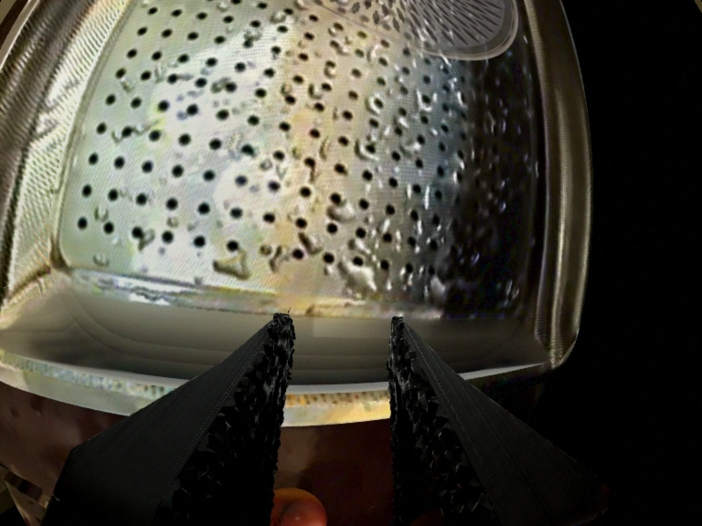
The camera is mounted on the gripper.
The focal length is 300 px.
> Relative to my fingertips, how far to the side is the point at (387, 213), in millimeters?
Looks like 22 mm right.
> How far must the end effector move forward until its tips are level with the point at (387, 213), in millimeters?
Around 79 mm to go.
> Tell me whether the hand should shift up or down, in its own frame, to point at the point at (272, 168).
You'd move up.
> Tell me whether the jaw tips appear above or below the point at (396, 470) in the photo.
In the photo, the jaw tips are above the point at (396, 470).
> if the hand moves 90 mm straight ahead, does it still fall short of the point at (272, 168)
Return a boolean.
False
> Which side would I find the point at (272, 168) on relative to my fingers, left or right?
Left, I think.
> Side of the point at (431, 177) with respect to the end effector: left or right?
Right, judging by the image.
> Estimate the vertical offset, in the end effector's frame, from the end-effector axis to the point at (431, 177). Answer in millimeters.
You'd move 25 mm up.
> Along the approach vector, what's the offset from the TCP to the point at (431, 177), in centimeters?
That'd be 10.0 cm.
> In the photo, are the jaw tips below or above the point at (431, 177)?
The jaw tips appear below the point at (431, 177) in the photo.
